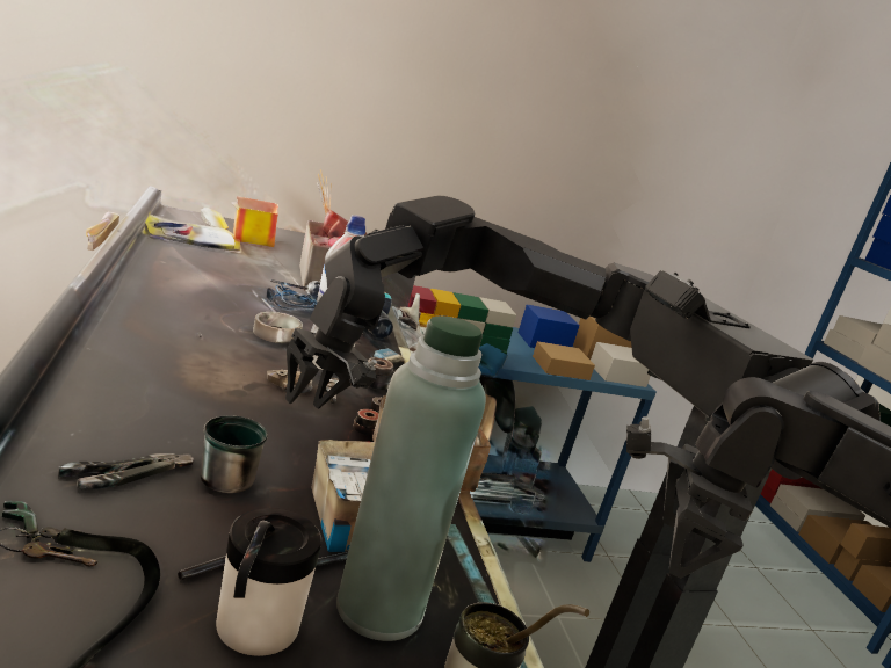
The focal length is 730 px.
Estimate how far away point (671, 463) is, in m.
0.84
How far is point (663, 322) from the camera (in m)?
1.14
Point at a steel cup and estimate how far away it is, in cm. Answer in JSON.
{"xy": [229, 466], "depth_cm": 87.7}
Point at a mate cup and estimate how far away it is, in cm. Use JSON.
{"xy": [473, 644], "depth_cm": 65.9}
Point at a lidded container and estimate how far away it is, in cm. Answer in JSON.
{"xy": [279, 616], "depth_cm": 66.4}
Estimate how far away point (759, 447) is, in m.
0.73
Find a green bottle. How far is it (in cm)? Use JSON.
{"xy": [376, 574], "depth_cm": 70.8}
